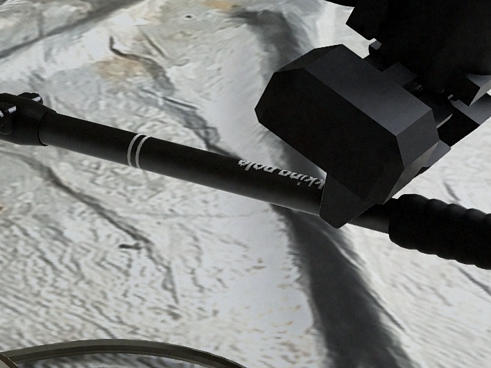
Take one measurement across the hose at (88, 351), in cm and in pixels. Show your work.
Physical size ≈ 9.0 cm
Edge pixels: (11, 350), (214, 354)
Apparent size = sqrt((214 - 11)^2 + (354 - 350)^2) = 203 px
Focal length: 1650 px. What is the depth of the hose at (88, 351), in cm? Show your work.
Distance from the camera = focal length * physical size / apparent size = 1650 * 9.0 / 203 = 73.2 cm
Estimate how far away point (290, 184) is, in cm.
73.6
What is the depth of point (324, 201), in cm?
72.0
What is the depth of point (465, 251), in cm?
70.0
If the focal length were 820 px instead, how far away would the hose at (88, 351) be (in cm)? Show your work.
Distance from the camera = focal length * physical size / apparent size = 820 * 9.0 / 203 = 36.4 cm
